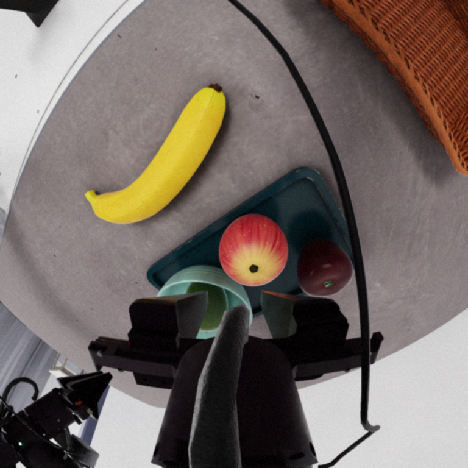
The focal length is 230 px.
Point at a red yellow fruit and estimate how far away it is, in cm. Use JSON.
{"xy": [247, 248], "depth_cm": 19.9}
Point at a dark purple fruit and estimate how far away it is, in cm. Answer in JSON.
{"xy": [321, 263], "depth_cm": 21.6}
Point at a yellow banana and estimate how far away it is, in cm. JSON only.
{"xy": [112, 208], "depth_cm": 22.6}
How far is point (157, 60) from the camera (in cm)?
17.6
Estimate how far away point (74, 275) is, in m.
0.342
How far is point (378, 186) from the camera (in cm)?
23.0
